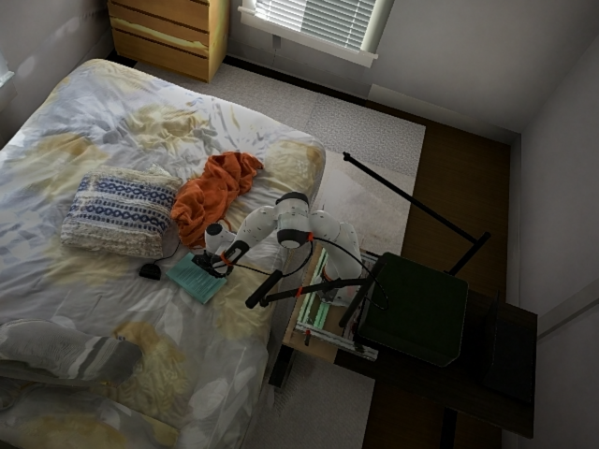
The distance between the lens and the orange blanket seen at <203, 207> is 2.45 m.
Judging by eye, the grey striped cushion seen at <22, 349> is 1.77 m from the camera.
In terms of distance to the camera, between the spot at <417, 385> and the spot at <221, 175> the larger belongs to the spot at <221, 175>.
